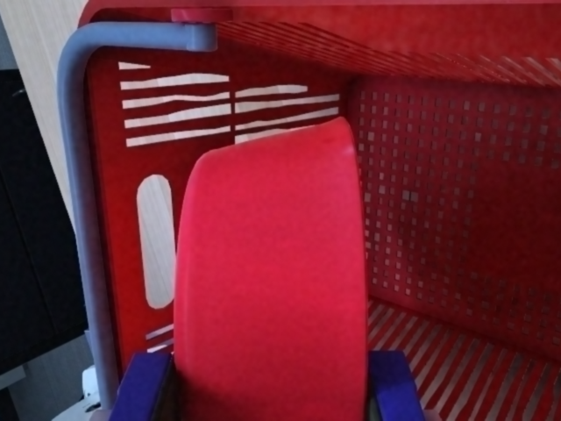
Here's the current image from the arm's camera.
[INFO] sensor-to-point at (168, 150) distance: 214 millimeters
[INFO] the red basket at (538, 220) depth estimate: 239 millimeters
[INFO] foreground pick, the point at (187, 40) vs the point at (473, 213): the point at (187, 40)
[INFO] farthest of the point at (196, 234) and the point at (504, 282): the point at (504, 282)
